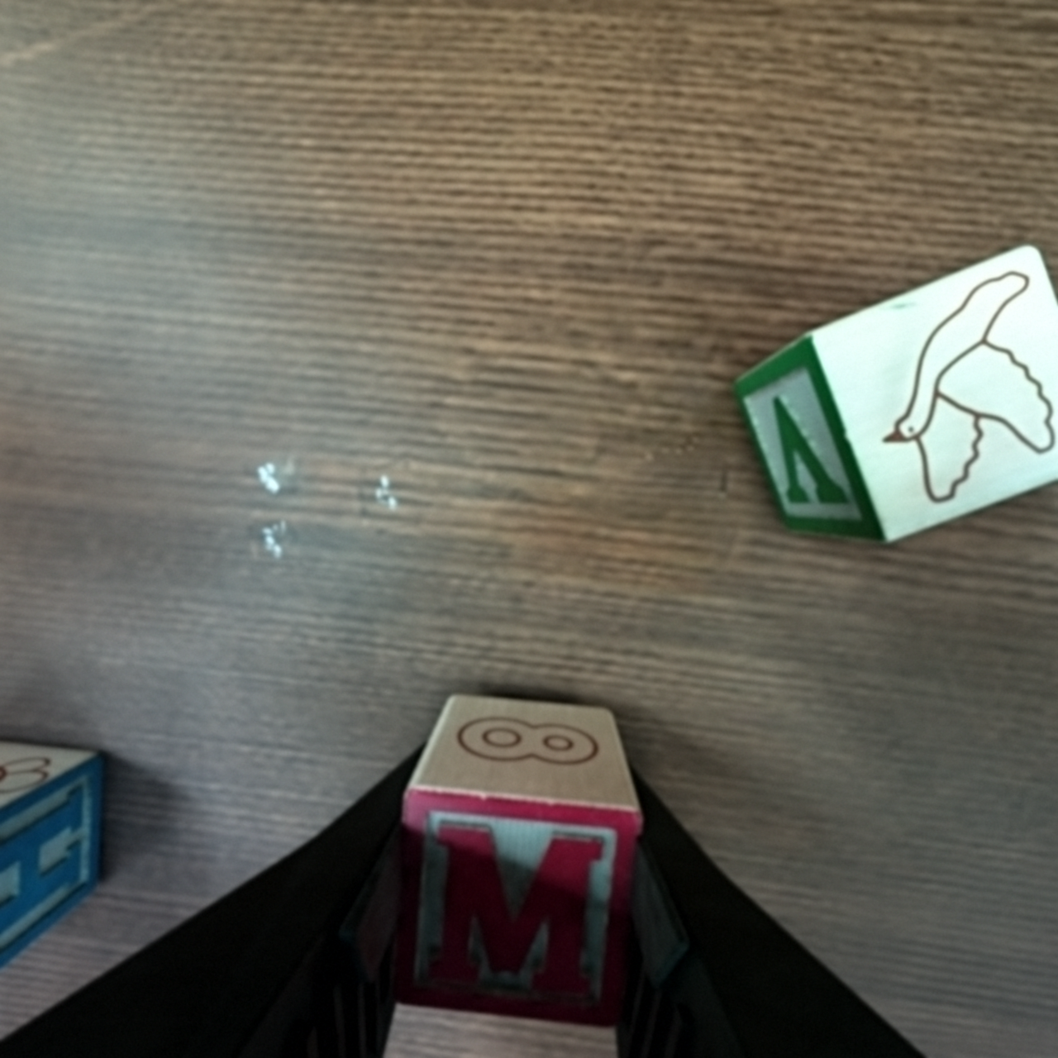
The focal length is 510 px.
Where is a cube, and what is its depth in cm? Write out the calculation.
Location: (549, 884)
Edge pixels: (404, 847), (632, 871)
Apparent size = √((632 - 404)² + (871 - 847)²) = 229 px
Physical size ≈ 2.8 cm
Distance = focal length × physical size / apparent size = 510 × 2.8 / 229 = 6.2 cm
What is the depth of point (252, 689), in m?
0.104
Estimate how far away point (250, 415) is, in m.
0.101
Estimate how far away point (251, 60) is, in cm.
9.8
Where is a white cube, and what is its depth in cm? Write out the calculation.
Location: (884, 402)
Edge pixels: (879, 304), (958, 514)
Apparent size = √((958 - 879)² + (514 - 304)²) = 224 px
Physical size ≈ 2.9 cm
Distance = focal length × physical size / apparent size = 510 × 2.9 / 224 = 6.6 cm
